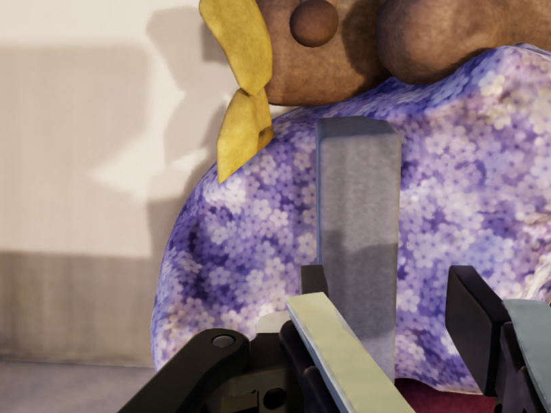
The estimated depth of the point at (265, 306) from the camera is 0.245m.
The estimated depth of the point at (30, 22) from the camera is 0.278m.
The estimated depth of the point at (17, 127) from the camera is 0.291m.
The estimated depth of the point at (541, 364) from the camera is 0.097m.
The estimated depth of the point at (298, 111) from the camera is 0.280m.
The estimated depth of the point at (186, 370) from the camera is 0.109m.
